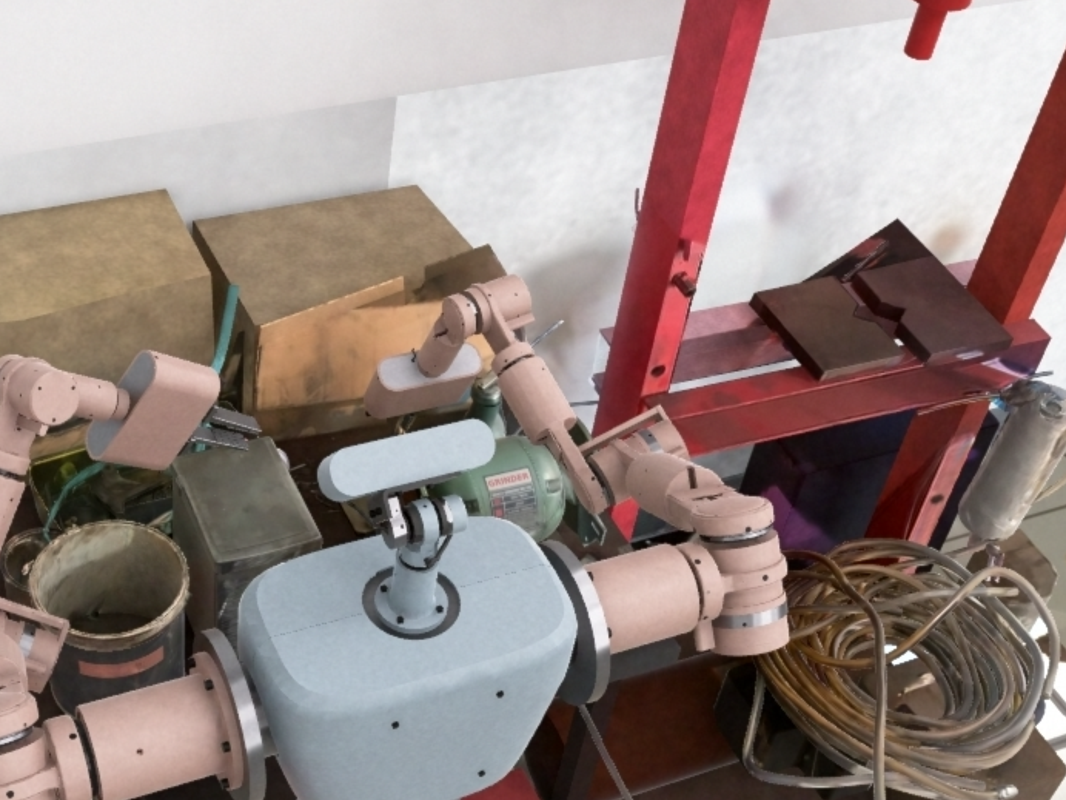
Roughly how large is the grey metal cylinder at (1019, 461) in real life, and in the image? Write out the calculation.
True size ≈ 29.4 cm
Edge pixels: (975, 534), (1064, 390)
Size in the image = √((1064 - 975)² + (534 - 390)²) = 169 px
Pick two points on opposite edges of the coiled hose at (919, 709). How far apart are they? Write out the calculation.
True size ≈ 43.6 cm
Edge pixels: (754, 666), (1027, 738)
Size in the image = √((1027 - 754)² + (738 - 666)²) = 282 px
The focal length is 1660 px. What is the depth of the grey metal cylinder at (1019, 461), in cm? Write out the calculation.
Depth = focal length · true size / size in the image = 1660 · 29.4 / 169 = 288.8 cm
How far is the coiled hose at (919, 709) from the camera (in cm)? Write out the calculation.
Depth = focal length · true size / size in the image = 1660 · 43.6 / 282 = 256.7 cm
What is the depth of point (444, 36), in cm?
246.7
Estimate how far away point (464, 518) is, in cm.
145.6
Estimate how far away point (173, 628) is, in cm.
205.5
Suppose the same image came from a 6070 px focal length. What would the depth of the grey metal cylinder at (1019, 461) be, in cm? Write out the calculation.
Depth = focal length · true size / size in the image = 6070 · 29.4 / 169 = 1056.0 cm
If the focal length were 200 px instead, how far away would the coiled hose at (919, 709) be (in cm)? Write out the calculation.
Depth = focal length · true size / size in the image = 200 · 43.6 / 282 = 30.9 cm
